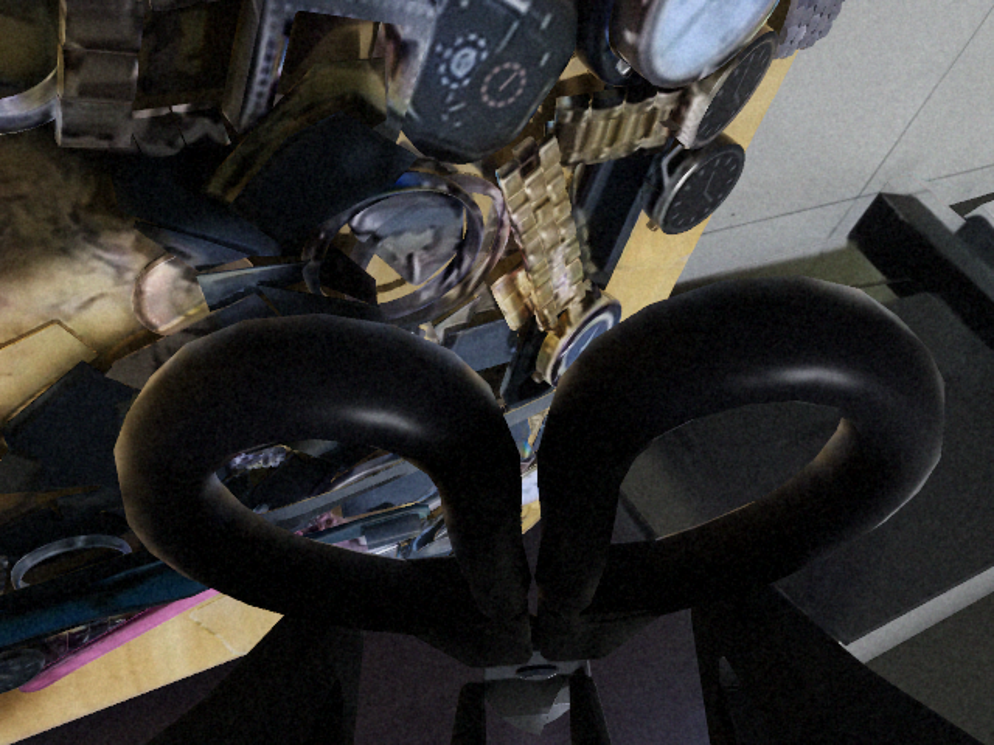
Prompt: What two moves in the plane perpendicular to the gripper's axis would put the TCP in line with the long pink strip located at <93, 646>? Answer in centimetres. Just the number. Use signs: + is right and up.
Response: (-15.6, -16.1)

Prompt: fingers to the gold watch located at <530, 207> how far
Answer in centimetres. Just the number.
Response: 13.1

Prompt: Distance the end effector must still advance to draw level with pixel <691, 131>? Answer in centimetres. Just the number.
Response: 13.6

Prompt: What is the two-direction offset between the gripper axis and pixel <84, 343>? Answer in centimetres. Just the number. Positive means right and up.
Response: (-10.7, -1.4)

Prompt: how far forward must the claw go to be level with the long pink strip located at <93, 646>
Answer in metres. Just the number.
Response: 0.128

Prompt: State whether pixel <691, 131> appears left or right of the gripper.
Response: right

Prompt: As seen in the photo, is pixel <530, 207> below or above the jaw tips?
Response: above

